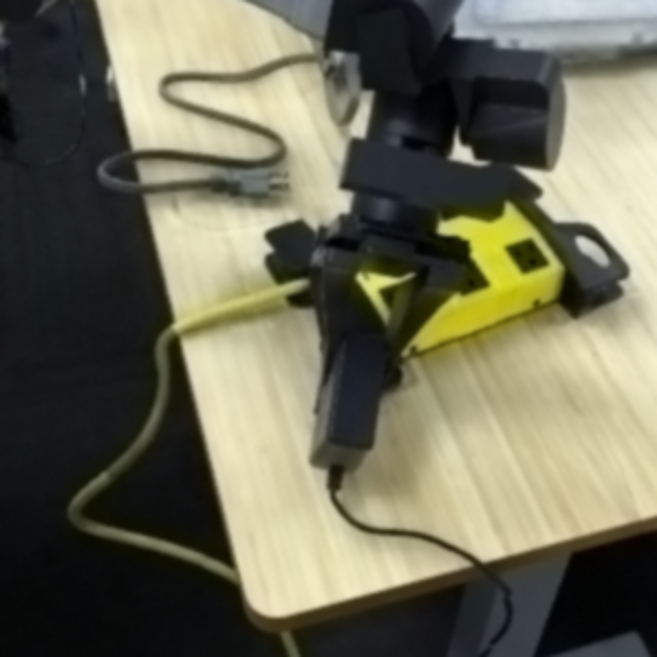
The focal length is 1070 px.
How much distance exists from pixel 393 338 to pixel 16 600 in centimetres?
109.6

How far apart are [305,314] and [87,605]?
92.4cm

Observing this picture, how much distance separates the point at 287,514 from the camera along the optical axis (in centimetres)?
70.1

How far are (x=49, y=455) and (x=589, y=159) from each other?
43.35 inches

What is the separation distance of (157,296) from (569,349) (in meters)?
1.31

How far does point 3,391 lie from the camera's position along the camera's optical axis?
1.85 m

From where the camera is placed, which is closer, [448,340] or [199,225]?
[448,340]

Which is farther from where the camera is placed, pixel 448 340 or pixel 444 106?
pixel 448 340

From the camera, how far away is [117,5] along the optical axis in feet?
3.64

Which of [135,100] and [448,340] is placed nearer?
[448,340]

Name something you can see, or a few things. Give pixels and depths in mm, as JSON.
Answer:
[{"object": "yellow power cord", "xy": [128, 457], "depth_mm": 794}, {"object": "gray power cord", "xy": [195, 109], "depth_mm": 981}, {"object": "black power adapter", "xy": [351, 415], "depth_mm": 658}]

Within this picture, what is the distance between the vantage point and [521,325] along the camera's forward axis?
0.82 meters

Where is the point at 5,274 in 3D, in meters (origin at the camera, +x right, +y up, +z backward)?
(-0.591, 0.104, -2.036)

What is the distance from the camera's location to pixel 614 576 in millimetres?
1659

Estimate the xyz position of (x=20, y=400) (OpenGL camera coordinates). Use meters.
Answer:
(-0.502, -0.113, -1.837)

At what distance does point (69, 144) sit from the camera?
2.32 metres

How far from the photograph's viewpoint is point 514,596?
1.14 metres

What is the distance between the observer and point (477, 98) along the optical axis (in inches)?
24.57
